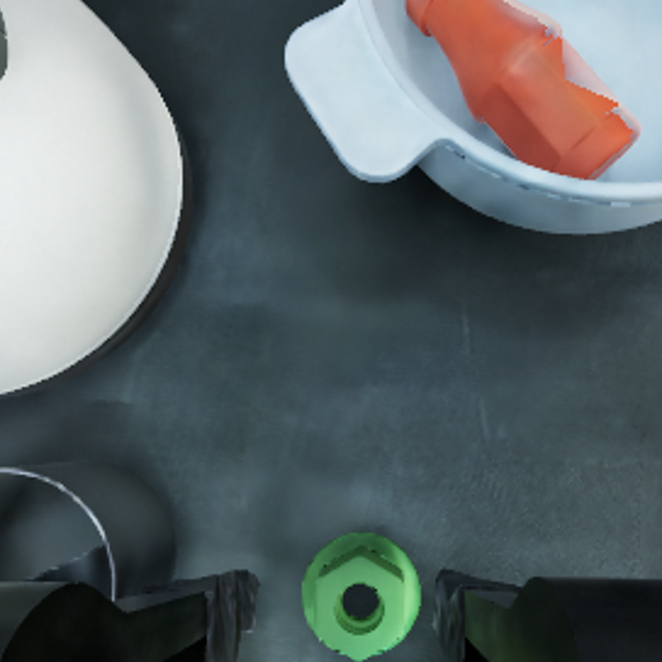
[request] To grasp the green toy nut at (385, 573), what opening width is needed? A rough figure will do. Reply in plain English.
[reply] The estimated width of the green toy nut at (385, 573) is 0.03 metres.
